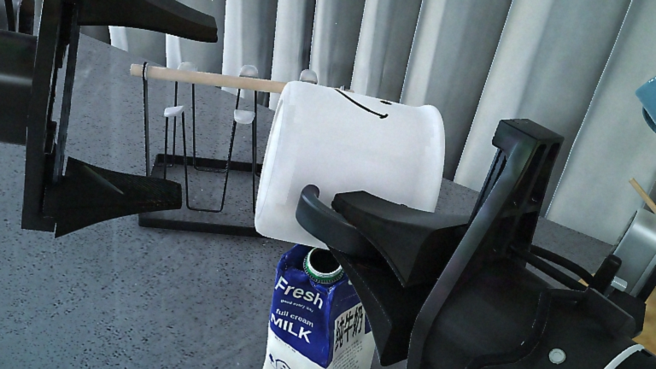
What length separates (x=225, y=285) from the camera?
74.7cm

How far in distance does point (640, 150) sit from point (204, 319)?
537mm

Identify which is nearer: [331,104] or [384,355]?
[384,355]

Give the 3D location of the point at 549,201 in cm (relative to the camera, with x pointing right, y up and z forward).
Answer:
(31.8, -2.4, 97.6)

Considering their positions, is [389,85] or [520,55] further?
[389,85]

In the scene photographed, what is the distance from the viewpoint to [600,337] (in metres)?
0.24

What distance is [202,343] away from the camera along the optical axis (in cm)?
68.1

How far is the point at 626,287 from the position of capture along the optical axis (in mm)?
300

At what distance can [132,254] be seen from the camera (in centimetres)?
76.4

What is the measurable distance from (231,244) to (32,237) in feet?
0.73

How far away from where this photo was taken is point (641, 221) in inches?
11.57

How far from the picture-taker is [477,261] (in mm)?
264

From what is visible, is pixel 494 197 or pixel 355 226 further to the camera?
pixel 355 226

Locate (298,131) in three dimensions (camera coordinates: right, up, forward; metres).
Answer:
(-0.015, 0.026, 0.335)

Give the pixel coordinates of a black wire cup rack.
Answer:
(266, 85)

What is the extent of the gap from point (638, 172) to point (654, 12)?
7.61 inches

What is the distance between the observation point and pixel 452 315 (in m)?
0.26

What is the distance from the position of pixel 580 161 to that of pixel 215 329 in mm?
505
